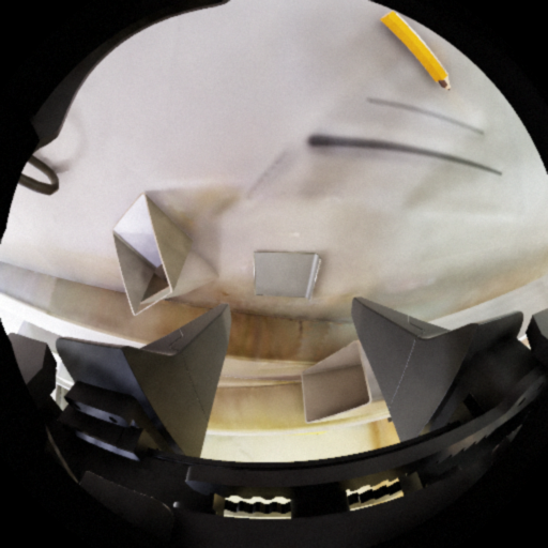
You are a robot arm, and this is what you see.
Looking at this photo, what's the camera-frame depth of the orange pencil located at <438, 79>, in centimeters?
6.1 centimeters
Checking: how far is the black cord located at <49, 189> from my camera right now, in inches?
3.1 inches
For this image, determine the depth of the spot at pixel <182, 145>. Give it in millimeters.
98 millimeters
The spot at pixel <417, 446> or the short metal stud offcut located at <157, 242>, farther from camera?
The short metal stud offcut located at <157, 242>
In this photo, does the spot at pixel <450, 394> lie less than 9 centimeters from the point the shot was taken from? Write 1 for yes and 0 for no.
1
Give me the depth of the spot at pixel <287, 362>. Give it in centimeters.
17.2 centimeters
